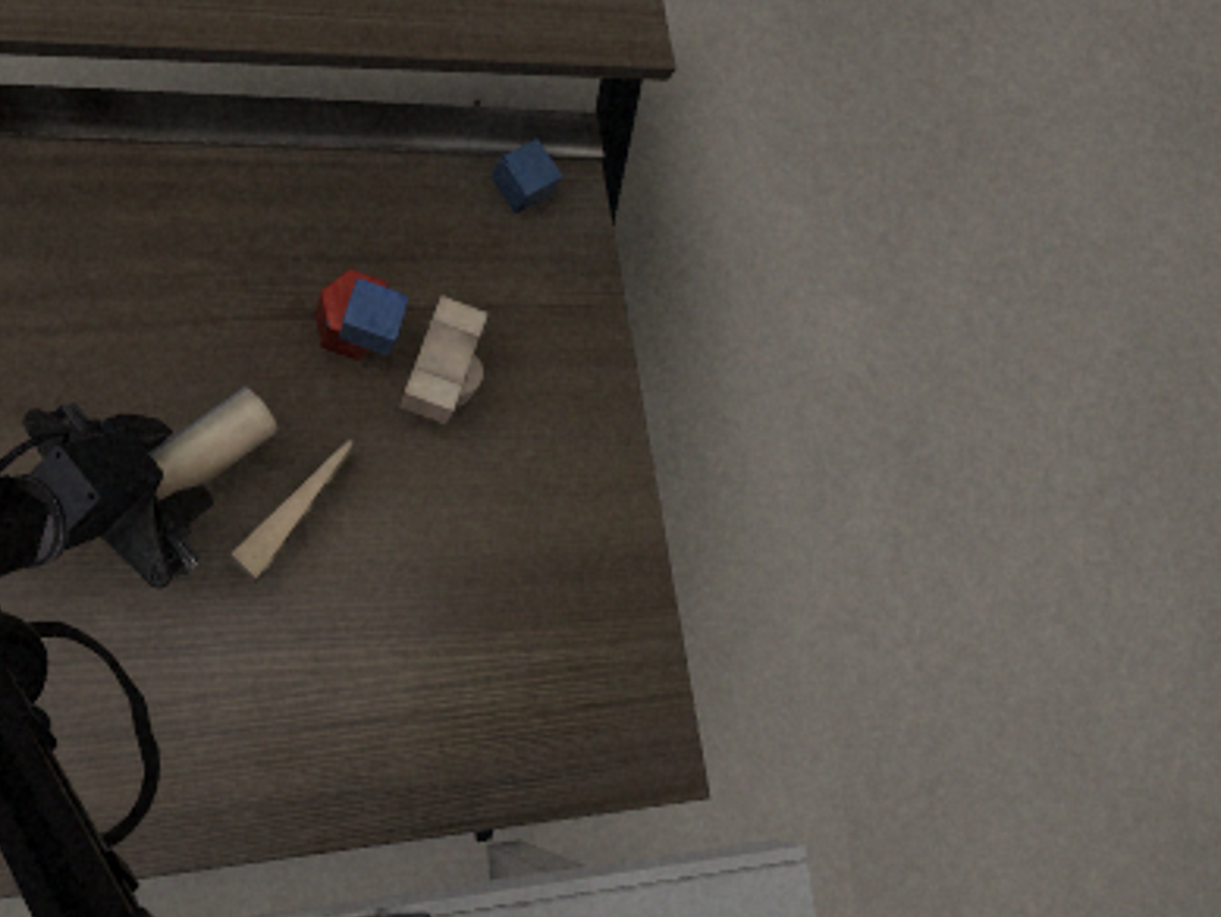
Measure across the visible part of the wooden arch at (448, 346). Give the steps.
Actual size ≈ 6.6 cm
Opposite edges: (424, 415), (464, 304)
Size in the image = sqrt((464 - 424)^2 + (415 - 304)^2) = 118 px
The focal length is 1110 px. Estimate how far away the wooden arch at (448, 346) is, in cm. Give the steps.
Distance from the camera = focal length * actual size / size in the image = 1110 * 6.6 / 118 = 62.1 cm
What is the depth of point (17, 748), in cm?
32.3
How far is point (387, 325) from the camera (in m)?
0.603
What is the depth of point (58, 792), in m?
0.310
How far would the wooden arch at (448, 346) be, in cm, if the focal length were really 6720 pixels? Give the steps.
Distance from the camera = focal length * actual size / size in the image = 6720 * 6.6 / 118 = 375.9 cm
